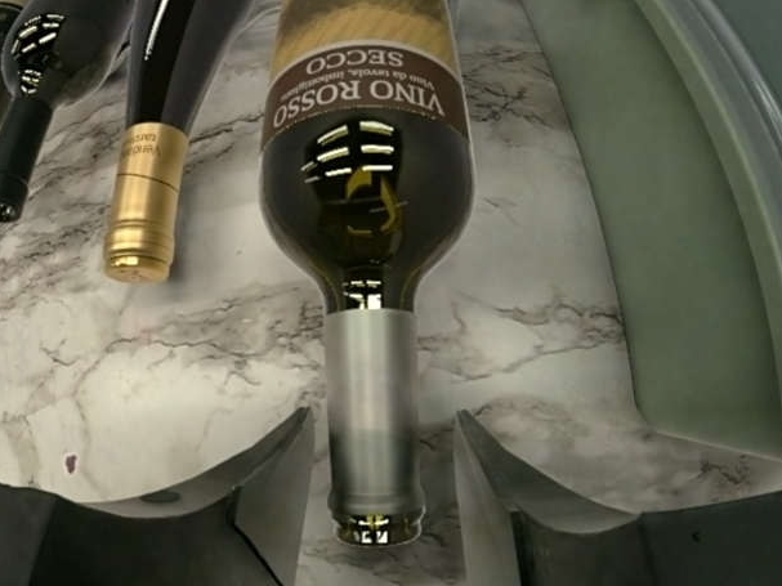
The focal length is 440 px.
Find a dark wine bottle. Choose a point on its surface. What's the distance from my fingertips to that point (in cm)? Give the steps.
Where the fingertips would meet: pixel (382, 400), depth ~ 14.1 cm
Dark wine bottle: pixel (353, 0), depth ~ 11.3 cm
Ahead = object depth - fingertip depth = 11.3 - 14.1 = -2.8 cm
Right of the fingertips ~ -1.0 cm
Down from the fingertips ~ -13.3 cm
Distance = sqrt(ahead**2 + right**2 + down**2) = sqrt((-2.8)**2 + (-1.0)**2 + (-13.3)**2) = 13.6 cm
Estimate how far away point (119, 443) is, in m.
0.171
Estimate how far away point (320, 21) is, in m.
0.115
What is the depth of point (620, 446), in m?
0.161
